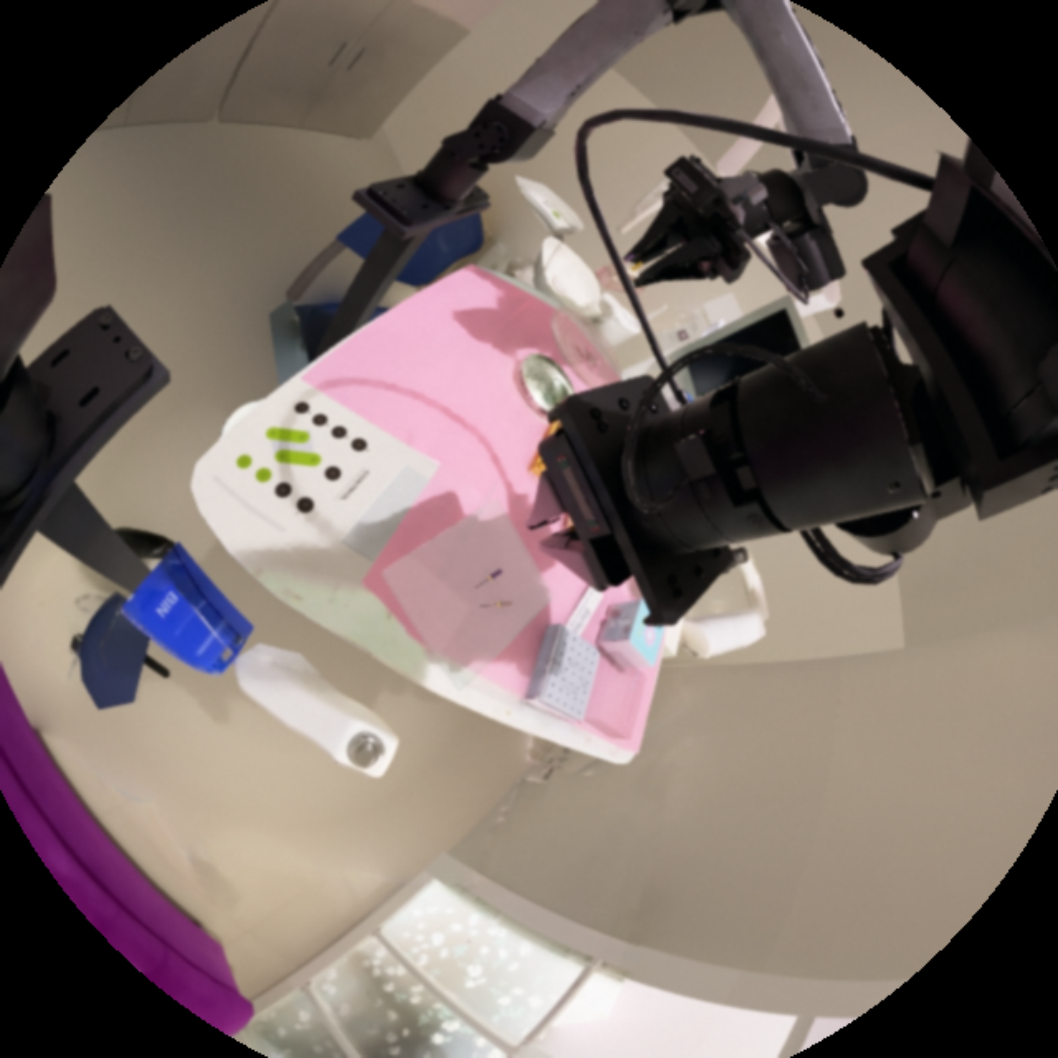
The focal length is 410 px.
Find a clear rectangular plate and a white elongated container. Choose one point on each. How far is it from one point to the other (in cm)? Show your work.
Clear rectangular plate: at (462, 566), depth ≈ 27.0 cm
White elongated container: at (300, 681), depth ≈ 21.9 cm
Gap across the image ≈ 12.5 cm
Depth gap = 27.0 - 21.9 = 5.1 cm
Distance = sqrt(gap across the image^2 + depth gap^2) = sqrt(12.5^2 + 5.1^2) = 13.5 cm
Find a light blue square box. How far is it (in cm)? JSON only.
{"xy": [622, 638], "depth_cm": 32.6}
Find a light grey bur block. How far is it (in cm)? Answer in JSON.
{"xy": [561, 648], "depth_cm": 29.2}
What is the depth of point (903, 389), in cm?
6.9
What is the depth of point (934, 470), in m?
0.09
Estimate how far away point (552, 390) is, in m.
0.40
